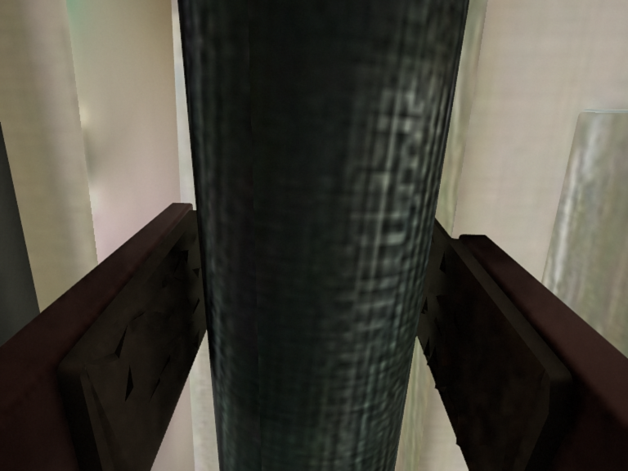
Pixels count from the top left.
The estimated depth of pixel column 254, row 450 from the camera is 6.0 cm.
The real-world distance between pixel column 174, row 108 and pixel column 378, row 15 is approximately 6.5 cm.
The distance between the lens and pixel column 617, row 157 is 7.4 cm.
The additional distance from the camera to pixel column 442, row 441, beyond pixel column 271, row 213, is 2.5 cm.
